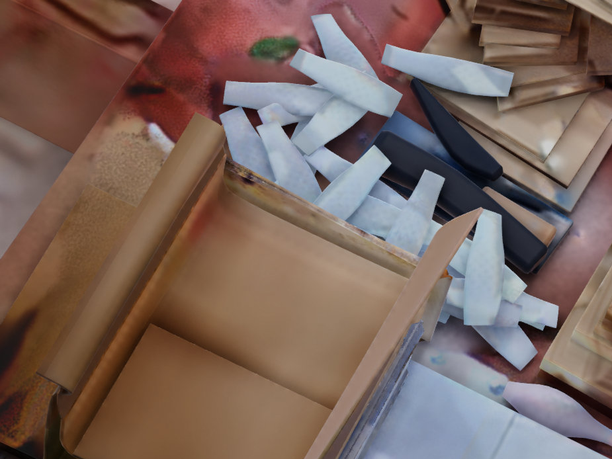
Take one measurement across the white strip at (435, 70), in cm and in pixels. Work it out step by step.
Real size ≈ 9.1 cm
Endpoints: (382, 58), (510, 87)
Size in the image = √((510 - 382)² + (87 - 58)²) = 131 px
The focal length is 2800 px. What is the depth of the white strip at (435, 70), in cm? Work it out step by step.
Distance = focal length · real size / size in the image = 2800 · 9.1 / 131 = 194.5 cm
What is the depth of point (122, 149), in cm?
189.9
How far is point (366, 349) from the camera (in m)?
1.767
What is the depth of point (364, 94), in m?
1.898
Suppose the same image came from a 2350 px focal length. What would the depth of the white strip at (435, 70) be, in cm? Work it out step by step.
Distance = focal length · real size / size in the image = 2350 · 9.1 / 131 = 163.2 cm
